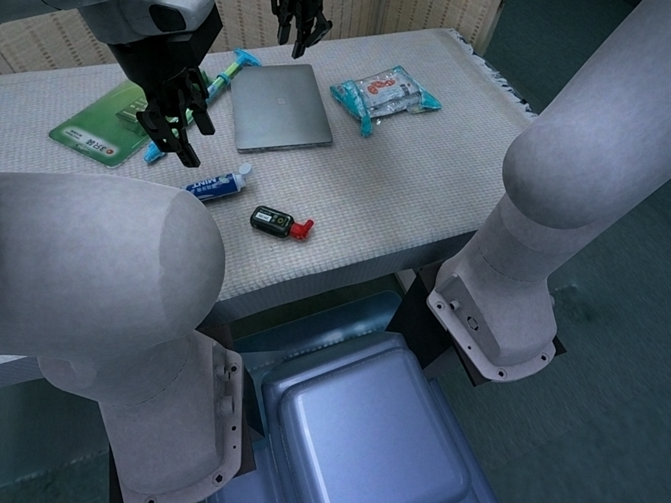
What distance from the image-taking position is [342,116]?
0.839 meters

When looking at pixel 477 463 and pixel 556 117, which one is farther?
pixel 477 463

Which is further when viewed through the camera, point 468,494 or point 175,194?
point 468,494

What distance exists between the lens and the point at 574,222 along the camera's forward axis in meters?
0.283

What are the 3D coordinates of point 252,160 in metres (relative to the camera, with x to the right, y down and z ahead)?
(-0.176, -0.195, 0.740)

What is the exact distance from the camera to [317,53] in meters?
0.977

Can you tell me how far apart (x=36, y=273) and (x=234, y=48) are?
4.403 ft

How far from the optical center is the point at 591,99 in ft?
0.844

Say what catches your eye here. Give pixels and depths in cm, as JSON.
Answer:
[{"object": "small black bottle", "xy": [277, 229], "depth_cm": 61.7}, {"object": "toothpaste tube", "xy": [213, 184], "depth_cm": 64.9}, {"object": "grey laptop", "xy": [263, 113], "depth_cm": 80.0}]

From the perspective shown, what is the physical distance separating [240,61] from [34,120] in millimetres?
475

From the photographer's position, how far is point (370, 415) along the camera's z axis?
465mm

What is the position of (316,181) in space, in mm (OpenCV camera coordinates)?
(-40, -145, 721)

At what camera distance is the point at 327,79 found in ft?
3.004

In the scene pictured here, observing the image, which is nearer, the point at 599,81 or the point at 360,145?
the point at 599,81

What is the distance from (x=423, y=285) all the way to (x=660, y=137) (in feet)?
1.299

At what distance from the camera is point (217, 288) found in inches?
8.71

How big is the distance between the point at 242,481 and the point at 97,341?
787mm

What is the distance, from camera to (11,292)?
6.52 inches
